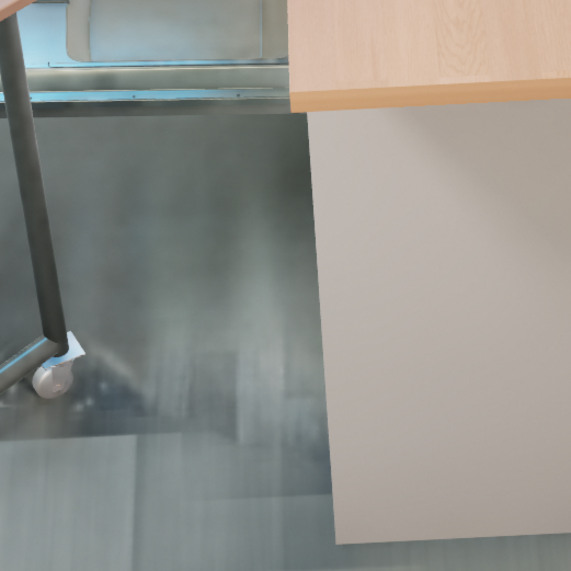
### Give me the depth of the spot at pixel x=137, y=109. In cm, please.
About 367 centimeters

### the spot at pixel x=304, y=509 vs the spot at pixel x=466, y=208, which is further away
The spot at pixel x=304, y=509

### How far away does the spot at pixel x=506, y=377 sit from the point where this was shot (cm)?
About 314 centimeters

